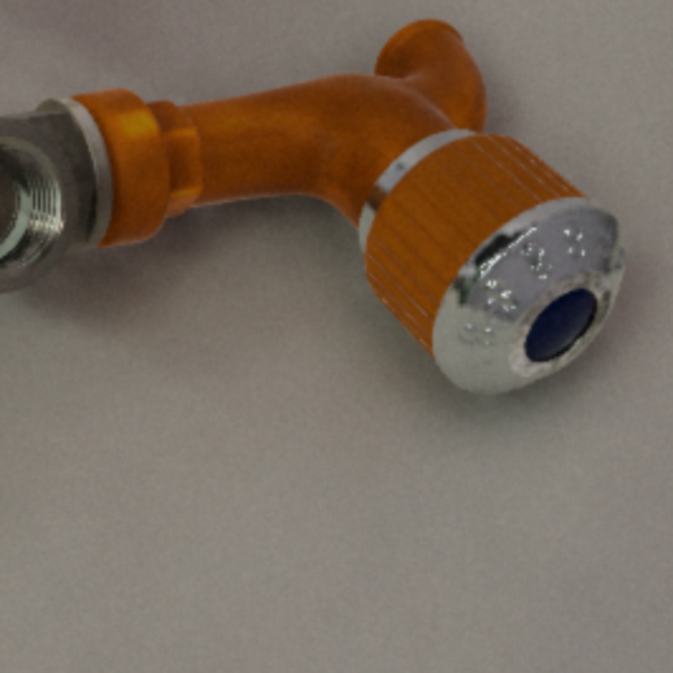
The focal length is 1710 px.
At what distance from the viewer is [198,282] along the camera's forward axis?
307 mm

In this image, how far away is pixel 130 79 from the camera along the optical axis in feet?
1.126

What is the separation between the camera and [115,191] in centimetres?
28.0

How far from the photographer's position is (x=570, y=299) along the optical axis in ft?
0.924

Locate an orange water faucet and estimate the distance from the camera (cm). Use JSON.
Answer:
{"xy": [481, 271], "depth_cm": 27.3}

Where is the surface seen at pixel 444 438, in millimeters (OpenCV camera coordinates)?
(18, 17, 292)

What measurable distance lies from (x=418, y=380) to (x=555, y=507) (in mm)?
33

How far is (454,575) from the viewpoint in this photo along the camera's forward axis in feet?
0.894

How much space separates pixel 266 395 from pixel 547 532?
52 millimetres

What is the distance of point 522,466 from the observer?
0.291 metres

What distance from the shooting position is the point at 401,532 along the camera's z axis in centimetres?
27.7

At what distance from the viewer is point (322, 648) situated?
0.259m

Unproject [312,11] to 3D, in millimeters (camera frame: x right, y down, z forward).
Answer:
(-5, -71, 370)
